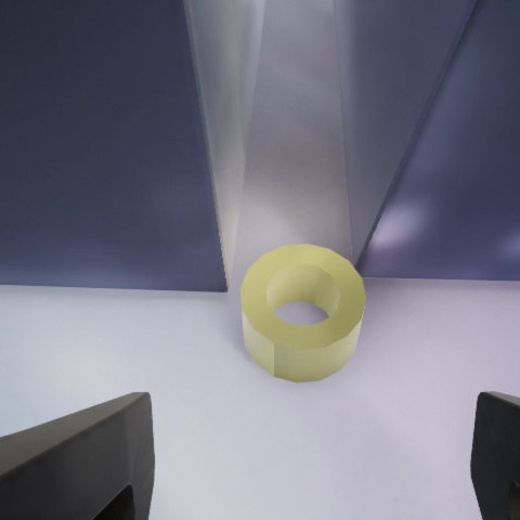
Q1. Compared with the jaws, is the surface at x=436, y=268 on the left or the right? Return JSON.
A1. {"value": "right"}

Q2. How much do the fingers need to go left or right to get in line with the surface at x=17, y=193 (cm)? Return JSON. Count left as positive.
A2. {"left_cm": 5.0}

Q3. What's the along-axis gap between the gripper tips and the surface at x=17, y=193 (cm)? Return JSON.
A3. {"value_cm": 2.5}

Q4. Tell me the horizontal and vertical moves to align the end effector with the surface at x=483, y=142. Answer in cm. Return JSON. Use signs: + is left and up.
A4. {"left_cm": -2.8, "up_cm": 4.0}

Q5. How far ahead of the fingertips, along the gripper's axis, is the surface at x=483, y=142 (cm)? Return JSON.
A5. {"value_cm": 2.2}

Q6. Does the TCP fall short of the surface at x=436, y=268 after 2 cm along its heading? Return JSON.
A6. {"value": true}

